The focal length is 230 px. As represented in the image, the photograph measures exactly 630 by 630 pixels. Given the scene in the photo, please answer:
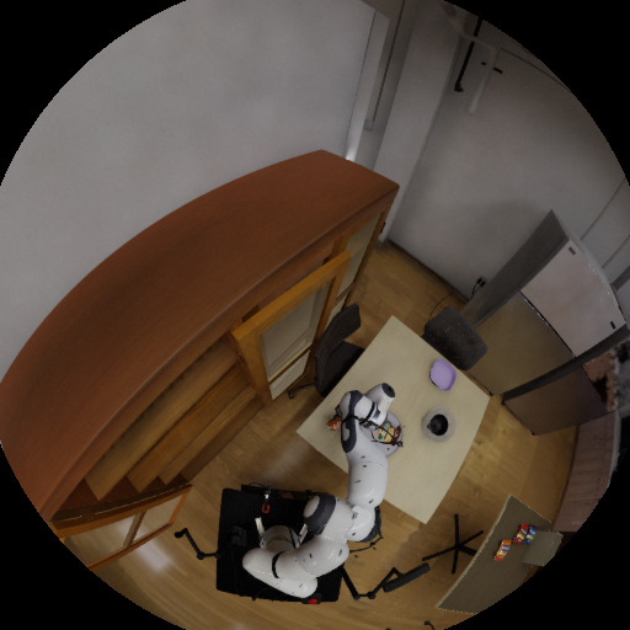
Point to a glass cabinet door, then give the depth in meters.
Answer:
(293, 321), 0.754 meters

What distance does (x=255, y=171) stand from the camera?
0.789m

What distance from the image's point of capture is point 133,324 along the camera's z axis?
42.0 cm

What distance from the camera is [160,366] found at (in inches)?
15.37

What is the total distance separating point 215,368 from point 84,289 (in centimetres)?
51.8

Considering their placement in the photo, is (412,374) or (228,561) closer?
(228,561)

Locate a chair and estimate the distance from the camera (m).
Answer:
(439, 346), 1.599 m

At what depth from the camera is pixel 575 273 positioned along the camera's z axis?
0.786 metres

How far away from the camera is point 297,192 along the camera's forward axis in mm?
729

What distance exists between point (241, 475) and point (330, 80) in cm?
244.1

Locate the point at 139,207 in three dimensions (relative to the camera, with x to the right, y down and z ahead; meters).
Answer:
(-0.535, -0.328, 0.521)

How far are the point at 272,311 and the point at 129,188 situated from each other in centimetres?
56.5

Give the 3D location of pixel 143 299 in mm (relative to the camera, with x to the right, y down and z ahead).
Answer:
(-409, -37, 454)

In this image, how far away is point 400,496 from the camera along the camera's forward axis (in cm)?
87.9

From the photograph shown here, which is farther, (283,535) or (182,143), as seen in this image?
(283,535)

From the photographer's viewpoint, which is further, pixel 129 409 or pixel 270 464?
pixel 270 464

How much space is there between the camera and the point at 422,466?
0.965 m

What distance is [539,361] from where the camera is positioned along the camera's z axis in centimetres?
128.7

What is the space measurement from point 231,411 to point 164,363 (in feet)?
3.244
